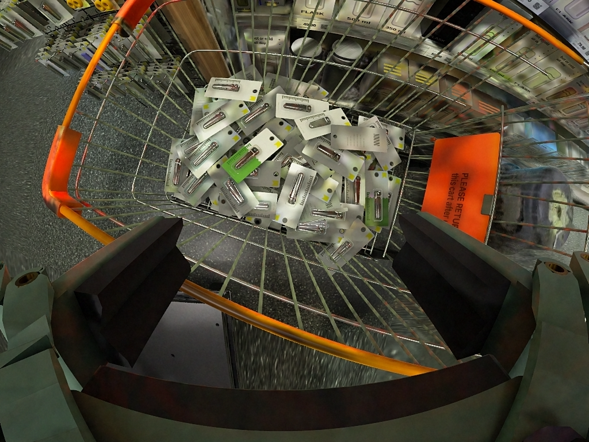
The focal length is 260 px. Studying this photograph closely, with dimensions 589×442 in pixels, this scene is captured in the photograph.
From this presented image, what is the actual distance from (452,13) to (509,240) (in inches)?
35.55

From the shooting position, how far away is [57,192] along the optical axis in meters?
0.23

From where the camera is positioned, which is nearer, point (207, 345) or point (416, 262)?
point (416, 262)

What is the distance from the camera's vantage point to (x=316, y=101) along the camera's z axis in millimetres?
513

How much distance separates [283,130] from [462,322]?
0.52m

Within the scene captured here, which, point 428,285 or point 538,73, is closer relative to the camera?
point 428,285

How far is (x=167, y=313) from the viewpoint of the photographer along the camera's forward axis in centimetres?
62.8

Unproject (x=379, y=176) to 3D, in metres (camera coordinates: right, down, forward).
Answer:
(0.185, -0.097, 0.536)

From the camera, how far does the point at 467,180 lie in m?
0.38

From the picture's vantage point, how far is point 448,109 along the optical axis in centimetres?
71.1

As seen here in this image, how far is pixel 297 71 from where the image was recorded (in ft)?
2.21

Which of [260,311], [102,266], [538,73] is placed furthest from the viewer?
[538,73]

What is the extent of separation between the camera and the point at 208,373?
0.64m

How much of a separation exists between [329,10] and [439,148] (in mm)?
399

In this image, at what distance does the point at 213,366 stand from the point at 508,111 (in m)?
0.94

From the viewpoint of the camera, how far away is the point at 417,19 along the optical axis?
415 millimetres

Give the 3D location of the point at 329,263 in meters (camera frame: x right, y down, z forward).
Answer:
(0.072, 0.088, 0.524)
